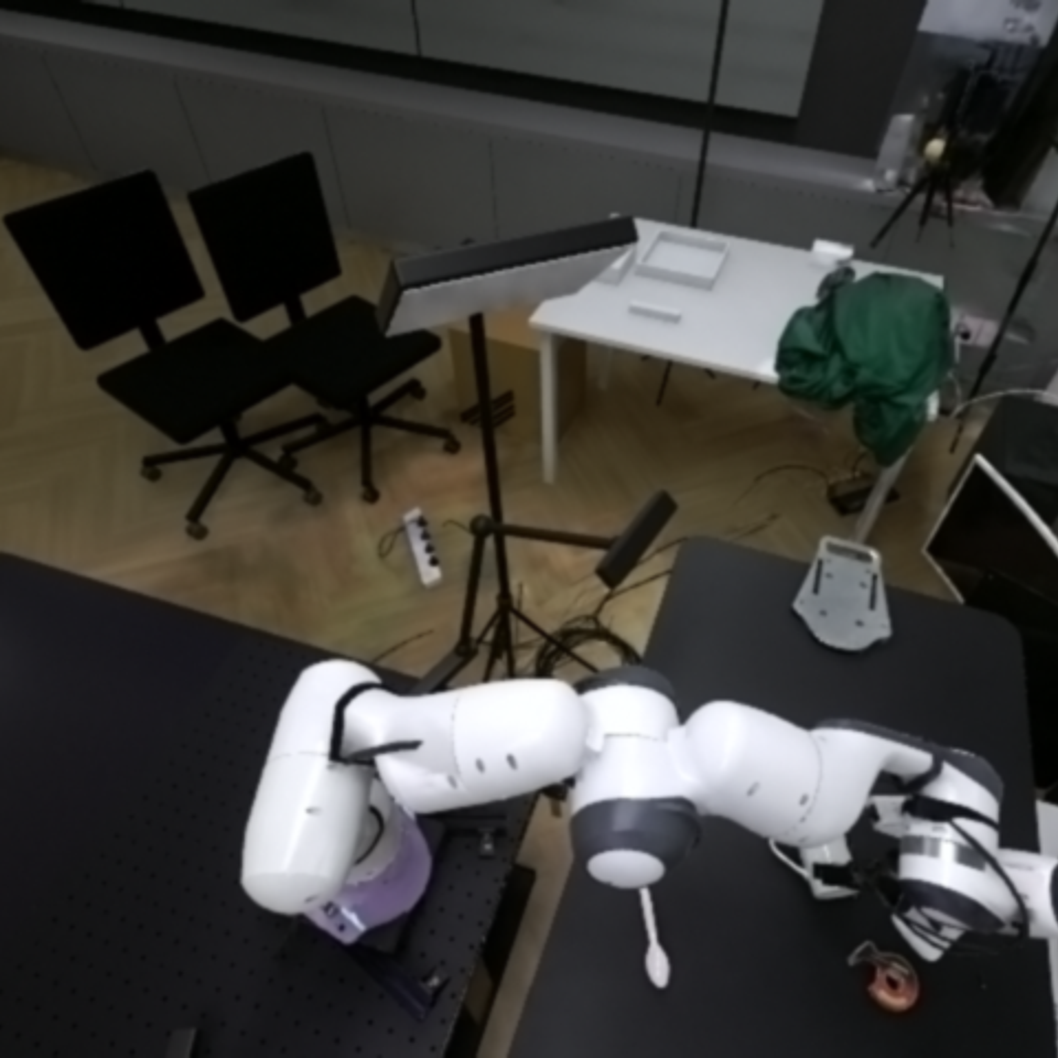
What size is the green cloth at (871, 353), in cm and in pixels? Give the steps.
True size ≈ 45.6 cm
Edge pixels: (830, 409), (925, 281)
Size in pixels = √((925 − 830)² + (409 − 281)²) = 159 px
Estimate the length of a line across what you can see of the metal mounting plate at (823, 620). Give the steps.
True size ≈ 17.0 cm
Edge pixels: (805, 579), (887, 615)
Size in pixels = √((887 − 805)² + (615 − 579)²) = 90 px
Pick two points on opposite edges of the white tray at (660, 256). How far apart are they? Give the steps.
True size ≈ 27.9 cm
Edge pixels: (644, 251), (722, 267)
Size in pixels = √((722 − 644)² + (267 − 251)²) = 80 px
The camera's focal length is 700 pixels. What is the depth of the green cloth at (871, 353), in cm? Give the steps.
Depth = focal length × true size / size in pixels = 700 × 45.6 / 159 = 200.8 cm
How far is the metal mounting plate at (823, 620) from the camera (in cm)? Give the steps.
Depth = focal length × true size / size in pixels = 700 × 17.0 / 90 = 132.2 cm
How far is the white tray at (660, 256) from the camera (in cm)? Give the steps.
Depth = focal length × true size / size in pixels = 700 × 27.9 / 80 = 244.1 cm
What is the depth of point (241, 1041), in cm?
89.8
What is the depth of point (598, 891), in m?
1.054
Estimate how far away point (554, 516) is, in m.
2.582
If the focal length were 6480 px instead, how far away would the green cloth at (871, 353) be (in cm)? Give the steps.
Depth = focal length × true size / size in pixels = 6480 × 45.6 / 159 = 1858.4 cm
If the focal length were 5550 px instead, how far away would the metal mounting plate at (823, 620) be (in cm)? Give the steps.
Depth = focal length × true size / size in pixels = 5550 × 17.0 / 90 = 1048.3 cm
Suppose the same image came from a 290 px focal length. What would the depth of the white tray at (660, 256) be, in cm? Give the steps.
Depth = focal length × true size / size in pixels = 290 × 27.9 / 80 = 101.1 cm
